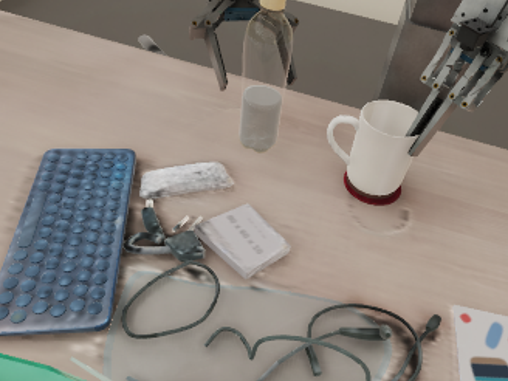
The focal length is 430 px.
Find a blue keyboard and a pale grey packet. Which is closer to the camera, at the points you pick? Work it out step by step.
Blue keyboard: at (75, 282), depth ~ 44.6 cm
Pale grey packet: at (192, 175), depth ~ 58.0 cm
Comparison: 44.6 < 58.0
Closer to the camera: blue keyboard
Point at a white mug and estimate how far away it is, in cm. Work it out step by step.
Pixel: (377, 124)
Opposite edges: (363, 106), (399, 184)
Span in the image = sqrt((399 - 363)**2 + (184 - 106)**2) = 86 px
Physical span ~ 11.6 cm
Depth = focal length * physical span / span in the image = 430 * 11.6 / 86 = 58.0 cm
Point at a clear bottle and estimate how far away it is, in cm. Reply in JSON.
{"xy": [268, 48], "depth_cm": 51.4}
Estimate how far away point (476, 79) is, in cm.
50.2
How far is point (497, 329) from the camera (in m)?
0.503
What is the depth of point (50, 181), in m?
0.533
